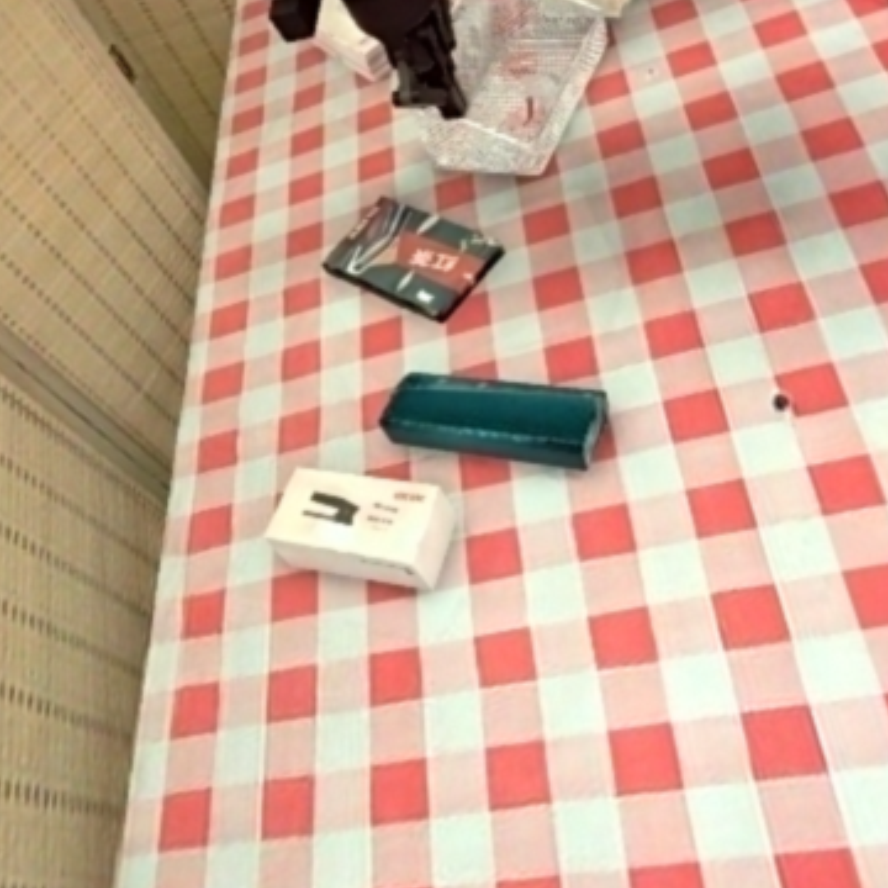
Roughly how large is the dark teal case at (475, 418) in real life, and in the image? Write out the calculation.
Actual size: about 17.3 cm
Opposite edges: (382, 409), (601, 431)
Size in the image = sqrt((601 - 382)^2 + (431 - 409)^2) = 220 px
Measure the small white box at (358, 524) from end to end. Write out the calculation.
Actual size: about 13.3 cm
Opposite edges: (276, 510), (448, 540)
Size in the image = sqrt((448 - 276)^2 + (540 - 510)^2) = 175 px
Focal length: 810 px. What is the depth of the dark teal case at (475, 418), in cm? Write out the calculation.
Depth = focal length * actual size / size in the image = 810 * 17.3 / 220 = 63.7 cm
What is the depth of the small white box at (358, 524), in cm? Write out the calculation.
Depth = focal length * actual size / size in the image = 810 * 13.3 / 175 = 61.6 cm
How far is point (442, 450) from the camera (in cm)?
64.5
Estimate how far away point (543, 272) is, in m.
0.707
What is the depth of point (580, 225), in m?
0.720
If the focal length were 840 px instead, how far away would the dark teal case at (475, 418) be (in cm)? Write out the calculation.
Depth = focal length * actual size / size in the image = 840 * 17.3 / 220 = 66.1 cm
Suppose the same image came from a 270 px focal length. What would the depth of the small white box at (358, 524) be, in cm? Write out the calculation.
Depth = focal length * actual size / size in the image = 270 * 13.3 / 175 = 20.5 cm
